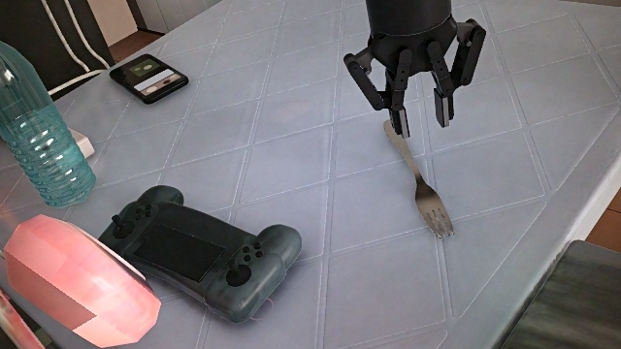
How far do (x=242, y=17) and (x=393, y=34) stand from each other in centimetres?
61.3

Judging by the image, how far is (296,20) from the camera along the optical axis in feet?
3.351

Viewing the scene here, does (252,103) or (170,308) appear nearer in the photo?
(170,308)

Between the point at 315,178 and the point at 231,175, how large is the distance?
108 mm

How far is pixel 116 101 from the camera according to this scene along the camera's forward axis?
3.073ft

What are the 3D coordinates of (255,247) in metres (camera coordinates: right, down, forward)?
(-0.051, 0.068, 0.559)

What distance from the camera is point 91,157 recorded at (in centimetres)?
82.1

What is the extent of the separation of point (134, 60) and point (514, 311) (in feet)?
2.510

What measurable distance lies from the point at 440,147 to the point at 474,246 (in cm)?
15.5

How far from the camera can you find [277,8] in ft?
3.548

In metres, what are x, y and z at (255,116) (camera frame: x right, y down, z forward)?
(-0.074, -0.078, 0.810)

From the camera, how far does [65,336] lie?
0.575 metres

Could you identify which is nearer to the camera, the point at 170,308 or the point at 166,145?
the point at 170,308

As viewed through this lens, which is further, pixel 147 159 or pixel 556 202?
pixel 147 159

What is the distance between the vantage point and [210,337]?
1.756 feet

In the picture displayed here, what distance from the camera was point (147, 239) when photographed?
61.0 cm

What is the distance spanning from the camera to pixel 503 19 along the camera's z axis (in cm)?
86.6
